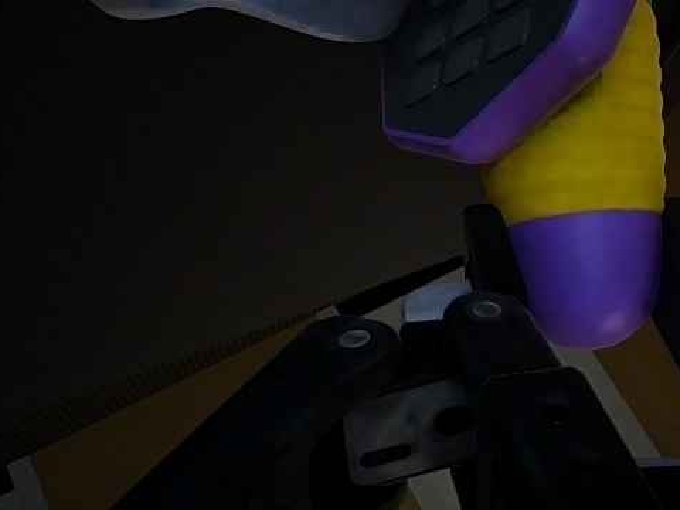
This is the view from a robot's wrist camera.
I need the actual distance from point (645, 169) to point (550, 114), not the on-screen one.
1.9 cm
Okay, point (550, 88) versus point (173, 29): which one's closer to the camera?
point (550, 88)
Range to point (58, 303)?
42.1 cm
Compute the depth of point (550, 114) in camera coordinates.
14.9 cm
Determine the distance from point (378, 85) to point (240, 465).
30.8 cm
